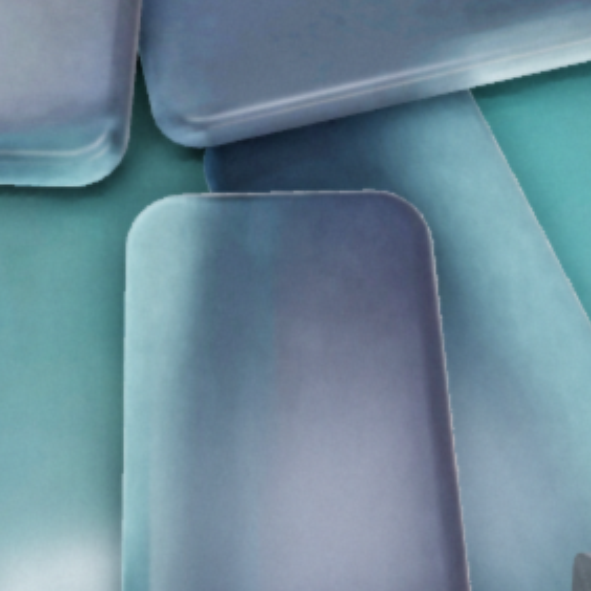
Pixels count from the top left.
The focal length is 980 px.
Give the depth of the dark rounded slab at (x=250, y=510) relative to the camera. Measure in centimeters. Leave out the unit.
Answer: 16.0
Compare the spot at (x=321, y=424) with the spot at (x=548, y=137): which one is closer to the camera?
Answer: spot at (x=321, y=424)
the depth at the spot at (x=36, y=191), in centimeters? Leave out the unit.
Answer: 18.7
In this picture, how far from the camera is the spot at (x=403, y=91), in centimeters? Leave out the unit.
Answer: 18.2
